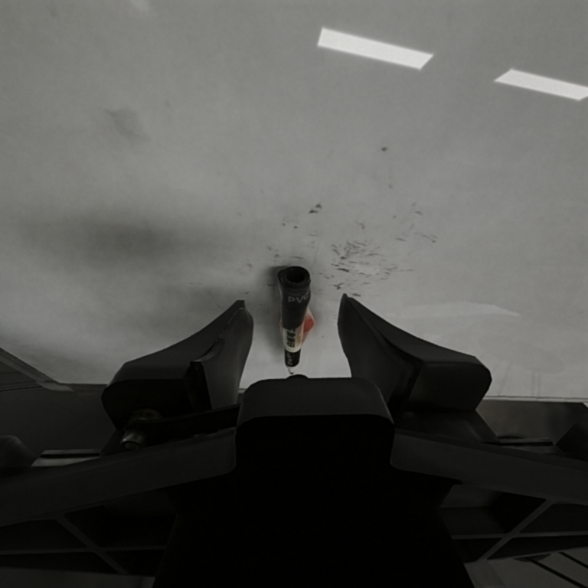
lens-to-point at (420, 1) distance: 7.2 centimeters
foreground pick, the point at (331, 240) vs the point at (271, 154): the point at (271, 154)
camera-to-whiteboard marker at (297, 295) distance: 13.0 centimeters
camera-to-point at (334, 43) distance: 7.8 centimeters
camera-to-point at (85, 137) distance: 9.7 centimeters
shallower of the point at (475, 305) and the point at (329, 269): the point at (329, 269)
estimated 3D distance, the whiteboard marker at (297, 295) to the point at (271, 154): 7.3 centimeters
